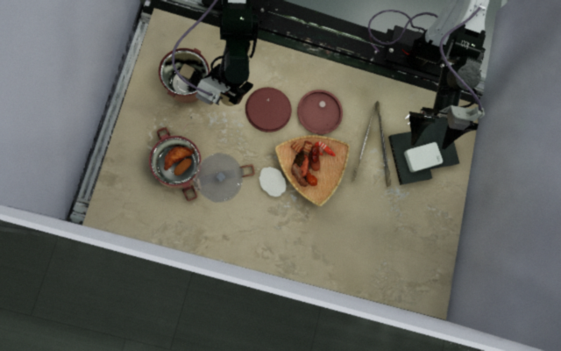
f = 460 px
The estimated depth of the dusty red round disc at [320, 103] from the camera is 4.8ft.
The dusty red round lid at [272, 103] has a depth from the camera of 4.7ft.
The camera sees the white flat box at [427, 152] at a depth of 4.7ft.
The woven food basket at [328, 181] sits 4.6ft from the camera.
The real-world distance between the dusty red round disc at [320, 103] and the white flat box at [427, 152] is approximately 1.2ft.
